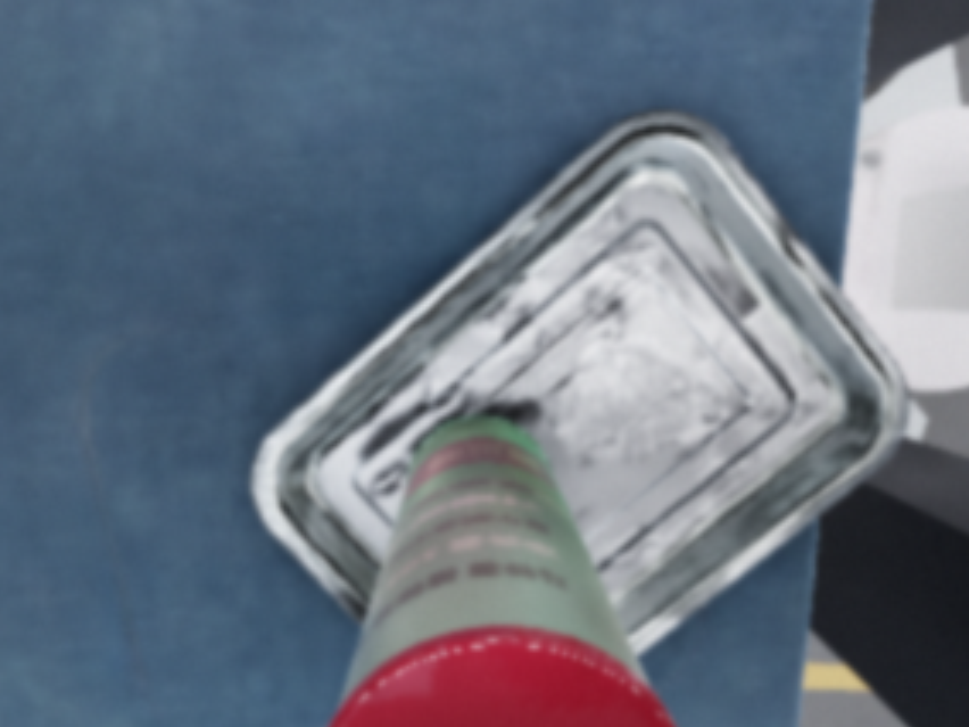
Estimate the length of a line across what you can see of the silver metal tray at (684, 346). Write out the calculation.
True span ≈ 18.7 cm
Edge pixels: (448, 273), (710, 600)
Span in pixels = √((710 - 448)² + (600 - 273)²) = 419 px
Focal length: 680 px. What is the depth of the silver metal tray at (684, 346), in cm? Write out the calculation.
Depth = focal length · true span / span in pixels = 680 · 18.7 / 419 = 30.3 cm
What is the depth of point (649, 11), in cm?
28.3
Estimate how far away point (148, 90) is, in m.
0.287
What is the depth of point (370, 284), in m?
0.302
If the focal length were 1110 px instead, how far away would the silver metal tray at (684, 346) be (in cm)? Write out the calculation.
Depth = focal length · true span / span in pixels = 1110 · 18.7 / 419 = 49.5 cm
